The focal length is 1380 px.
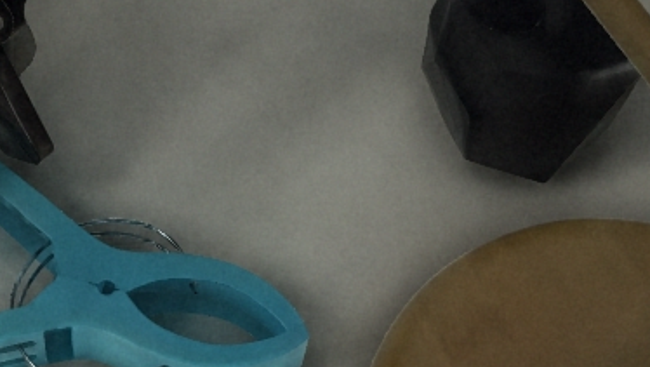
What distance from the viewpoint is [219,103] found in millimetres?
452

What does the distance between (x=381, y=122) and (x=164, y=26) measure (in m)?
0.081

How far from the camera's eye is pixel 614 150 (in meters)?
0.462

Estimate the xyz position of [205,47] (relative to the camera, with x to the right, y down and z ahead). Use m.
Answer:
(-0.040, -0.046, 0.464)

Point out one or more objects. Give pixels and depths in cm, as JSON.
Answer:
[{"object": "blue clamp", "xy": [105, 327], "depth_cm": 37.9}]

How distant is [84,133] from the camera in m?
0.439

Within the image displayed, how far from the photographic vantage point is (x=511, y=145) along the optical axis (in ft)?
1.409

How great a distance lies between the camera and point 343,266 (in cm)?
42.5

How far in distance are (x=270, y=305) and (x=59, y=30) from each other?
0.133 m

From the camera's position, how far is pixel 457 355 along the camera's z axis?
0.397m

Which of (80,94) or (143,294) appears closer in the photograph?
(143,294)

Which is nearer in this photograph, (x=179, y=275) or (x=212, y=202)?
(x=179, y=275)

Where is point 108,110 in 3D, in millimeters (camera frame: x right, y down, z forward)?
(-70, -24, 445)

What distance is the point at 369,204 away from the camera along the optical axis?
43.9cm

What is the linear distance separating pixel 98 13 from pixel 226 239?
0.319ft

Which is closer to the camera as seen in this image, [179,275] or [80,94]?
[179,275]

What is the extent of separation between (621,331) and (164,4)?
18.7cm

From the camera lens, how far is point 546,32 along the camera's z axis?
0.417m
